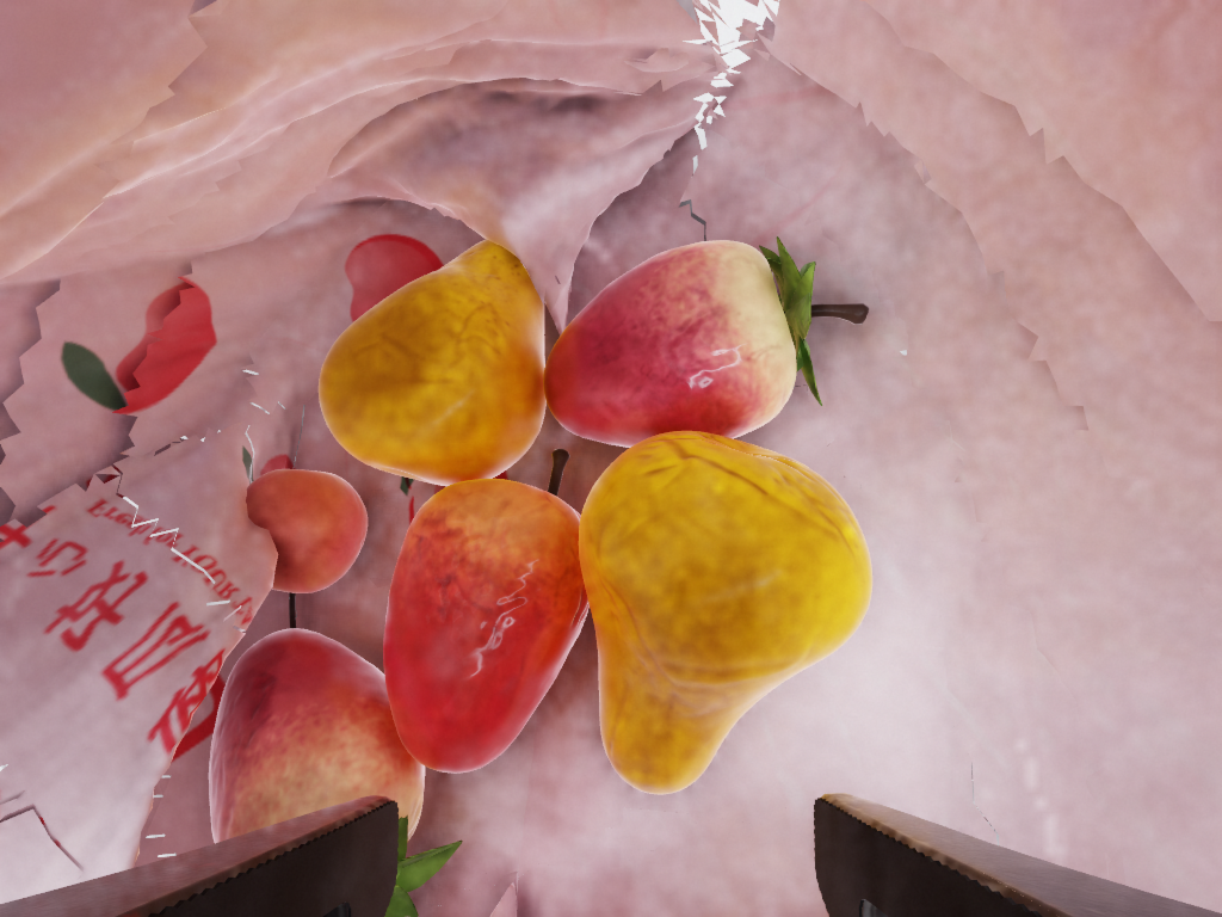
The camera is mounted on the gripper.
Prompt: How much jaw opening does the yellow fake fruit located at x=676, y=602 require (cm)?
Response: 6.5 cm

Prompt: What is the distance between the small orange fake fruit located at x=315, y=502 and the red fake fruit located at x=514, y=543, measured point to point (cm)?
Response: 7.4 cm

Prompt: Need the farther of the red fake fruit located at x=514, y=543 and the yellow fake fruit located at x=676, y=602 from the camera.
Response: the red fake fruit

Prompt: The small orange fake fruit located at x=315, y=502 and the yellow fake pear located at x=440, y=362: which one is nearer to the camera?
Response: the yellow fake pear

